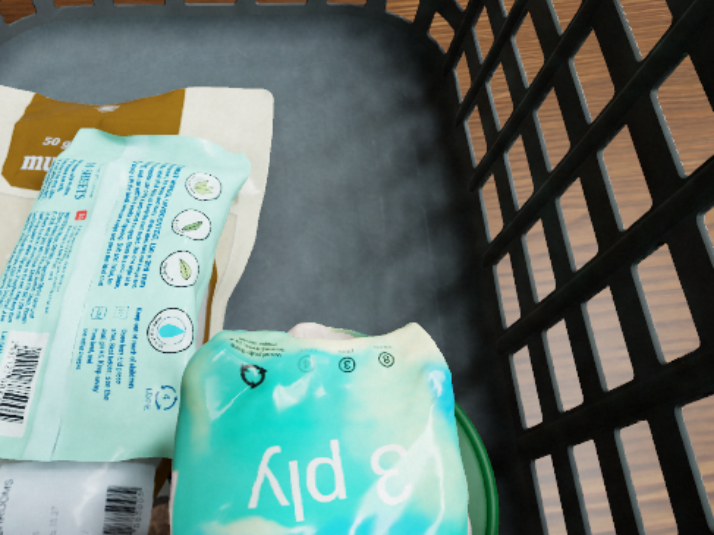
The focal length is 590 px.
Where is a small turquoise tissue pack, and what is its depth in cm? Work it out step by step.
Pixel: (288, 528)
Edges: (170, 520), (467, 511)
Size in the image = √((467 − 170)² + (520 − 511)²) = 297 px
True size ≈ 5.2 cm
Distance from the camera = focal length × true size / size in the image = 590 × 5.2 / 297 = 10.3 cm
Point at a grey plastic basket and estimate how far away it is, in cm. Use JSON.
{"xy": [398, 169], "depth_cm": 27.1}
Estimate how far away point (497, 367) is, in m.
0.215
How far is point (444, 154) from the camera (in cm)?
26.9
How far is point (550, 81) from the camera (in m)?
0.190
